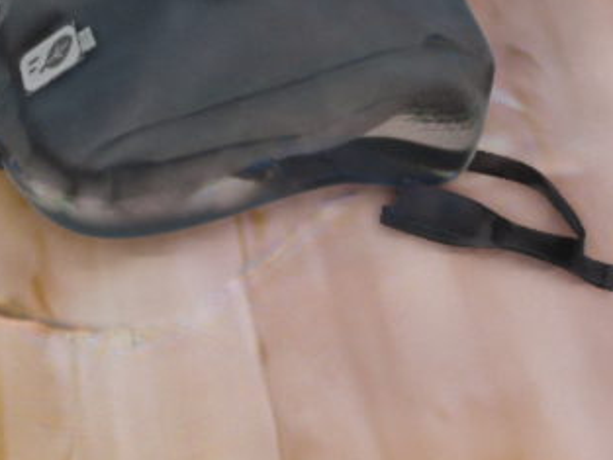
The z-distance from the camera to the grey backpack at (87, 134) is 0.866 m.
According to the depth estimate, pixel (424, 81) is 0.900 m from the camera.
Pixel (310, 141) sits 0.890 m from the camera.
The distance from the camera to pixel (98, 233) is 0.892 m.
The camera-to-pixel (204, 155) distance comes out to 0.869 m.
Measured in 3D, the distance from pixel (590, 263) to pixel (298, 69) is 0.319 m.
